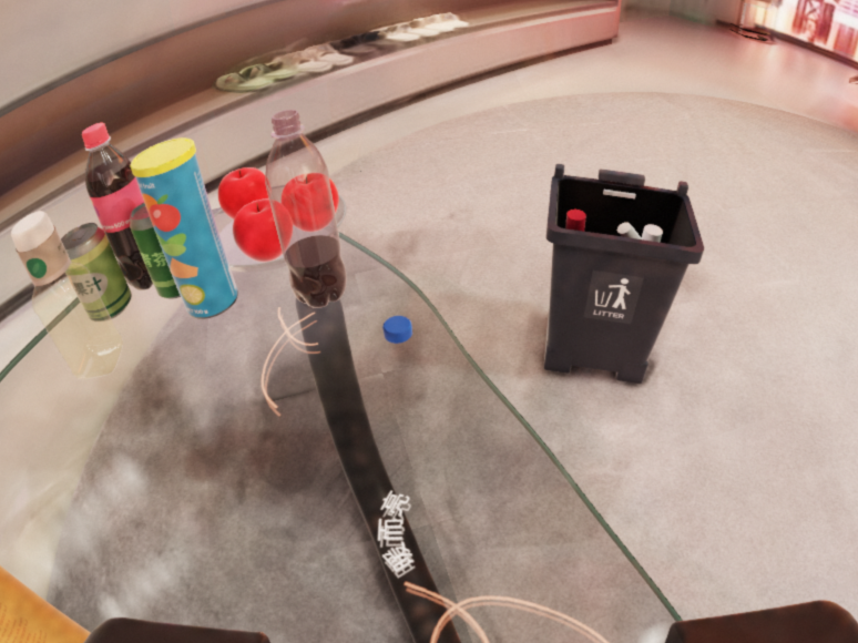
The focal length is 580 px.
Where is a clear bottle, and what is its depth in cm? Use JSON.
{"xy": [96, 350], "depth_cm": 53.0}
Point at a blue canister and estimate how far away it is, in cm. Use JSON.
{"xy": [186, 233], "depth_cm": 53.6}
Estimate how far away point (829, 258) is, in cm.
139.7
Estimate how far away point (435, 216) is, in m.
1.48
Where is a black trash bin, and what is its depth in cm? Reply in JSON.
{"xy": [606, 322], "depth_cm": 97.4}
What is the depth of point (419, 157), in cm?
173.1
